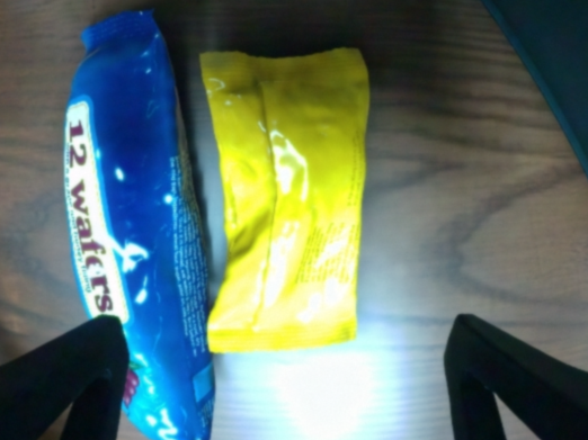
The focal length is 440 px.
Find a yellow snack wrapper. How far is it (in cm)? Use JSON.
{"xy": [300, 181], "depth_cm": 14.9}
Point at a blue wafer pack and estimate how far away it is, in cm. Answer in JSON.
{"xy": [132, 272], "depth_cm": 14.9}
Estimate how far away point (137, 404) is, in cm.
15.5
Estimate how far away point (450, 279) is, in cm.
19.0
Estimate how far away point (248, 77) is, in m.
0.146
